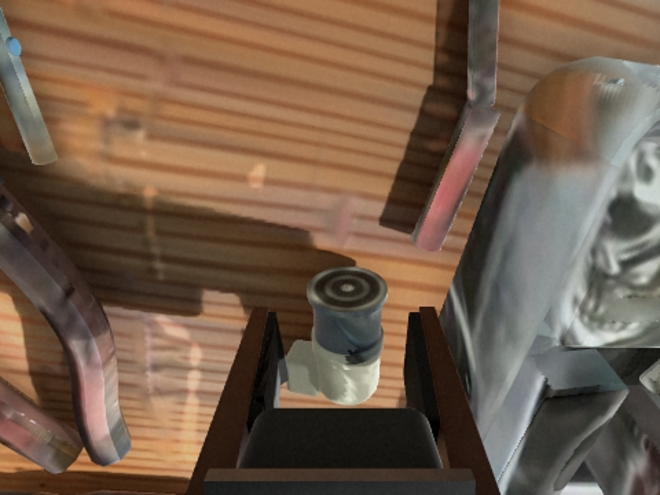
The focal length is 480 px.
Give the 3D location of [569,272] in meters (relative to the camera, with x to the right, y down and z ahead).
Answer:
(0.079, 0.008, 0.154)

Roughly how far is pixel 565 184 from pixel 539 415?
90 mm

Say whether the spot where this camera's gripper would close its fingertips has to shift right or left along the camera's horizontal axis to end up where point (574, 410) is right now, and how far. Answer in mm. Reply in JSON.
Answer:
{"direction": "right", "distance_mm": 75}

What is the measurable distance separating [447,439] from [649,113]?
74 mm

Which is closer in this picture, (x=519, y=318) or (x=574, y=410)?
(x=519, y=318)

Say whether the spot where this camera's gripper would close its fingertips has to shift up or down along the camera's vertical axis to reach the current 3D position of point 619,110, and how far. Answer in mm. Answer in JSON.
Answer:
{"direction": "up", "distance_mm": 55}

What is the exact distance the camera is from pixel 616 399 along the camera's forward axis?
0.505 feet

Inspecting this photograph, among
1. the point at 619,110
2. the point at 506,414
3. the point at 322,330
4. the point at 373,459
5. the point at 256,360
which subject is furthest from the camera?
the point at 506,414

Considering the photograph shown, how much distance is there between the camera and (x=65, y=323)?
0.140 meters

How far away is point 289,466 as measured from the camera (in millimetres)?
52

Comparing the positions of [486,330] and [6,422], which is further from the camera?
[6,422]

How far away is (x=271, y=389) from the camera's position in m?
0.121

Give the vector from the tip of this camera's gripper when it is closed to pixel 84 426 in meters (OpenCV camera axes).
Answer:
(-0.085, 0.031, 0.021)

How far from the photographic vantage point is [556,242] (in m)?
0.102

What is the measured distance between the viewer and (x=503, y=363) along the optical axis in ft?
0.378

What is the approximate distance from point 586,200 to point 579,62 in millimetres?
50

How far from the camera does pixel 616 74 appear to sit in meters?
0.104

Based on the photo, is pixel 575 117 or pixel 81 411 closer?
pixel 575 117

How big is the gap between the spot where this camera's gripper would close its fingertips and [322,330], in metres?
0.008

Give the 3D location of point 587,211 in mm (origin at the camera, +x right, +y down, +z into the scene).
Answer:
(51, -7, 93)

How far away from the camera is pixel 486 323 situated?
0.418 feet

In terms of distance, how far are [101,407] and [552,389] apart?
148 millimetres

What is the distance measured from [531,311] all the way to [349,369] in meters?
0.058

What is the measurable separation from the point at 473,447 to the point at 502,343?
3.1 cm

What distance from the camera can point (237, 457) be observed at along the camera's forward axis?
9.6cm

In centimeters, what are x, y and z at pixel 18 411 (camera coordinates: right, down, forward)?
(-10.2, 5.4, 16.0)

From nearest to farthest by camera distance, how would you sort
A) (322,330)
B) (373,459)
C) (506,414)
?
(373,459)
(322,330)
(506,414)
